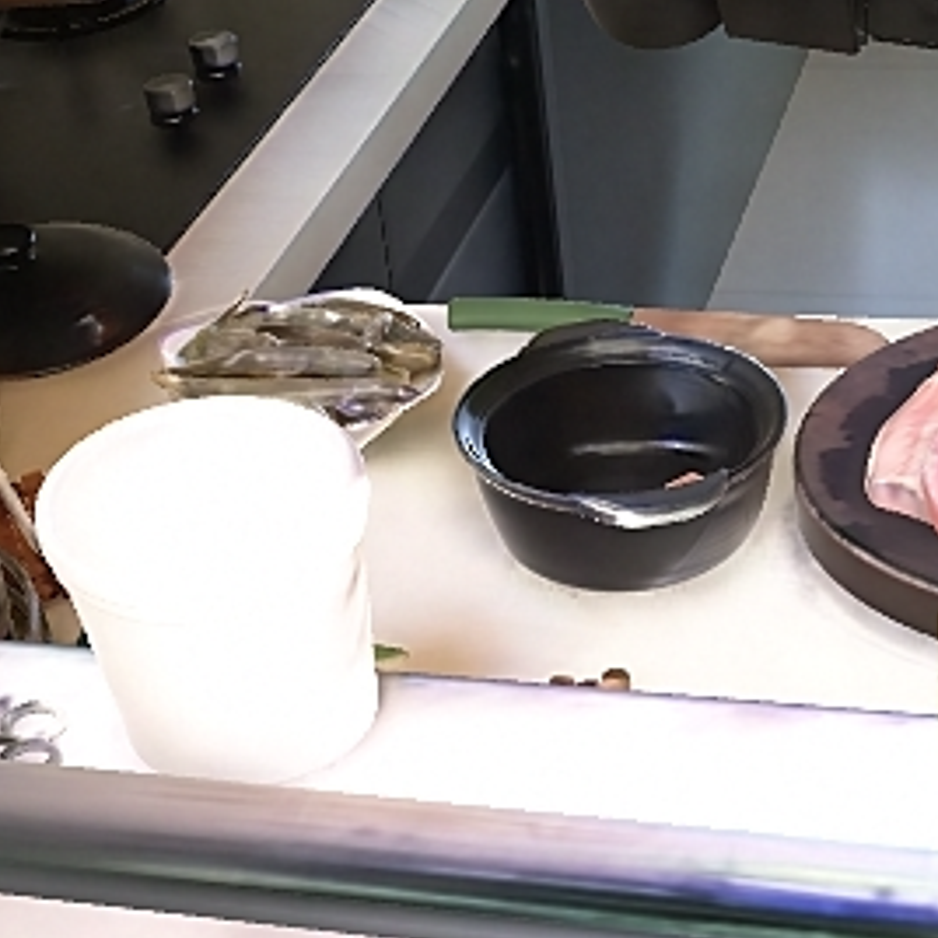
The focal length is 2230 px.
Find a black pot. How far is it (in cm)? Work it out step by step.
Location: (537, 442)
Edge pixels: (451, 417), (765, 495)
Apparent size = sqrt((765 - 451)^2 + (495 - 417)^2) = 324 px
Real size: about 17.9 cm
Depth = focal length * real size / apparent size = 2230 * 17.9 / 324 = 123.2 cm
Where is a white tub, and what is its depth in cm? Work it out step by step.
Location: (232, 586)
Edge pixels: (70, 596), (367, 585)
Apparent size = sqrt((367 - 70)^2 + (596 - 585)^2) = 297 px
Real size: about 11.3 cm
Depth = focal length * real size / apparent size = 2230 * 11.3 / 297 = 84.8 cm
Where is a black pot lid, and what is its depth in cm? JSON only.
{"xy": [47, 313], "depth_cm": 150.6}
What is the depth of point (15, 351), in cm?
149.3
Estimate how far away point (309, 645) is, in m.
0.846
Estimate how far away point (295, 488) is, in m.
0.853
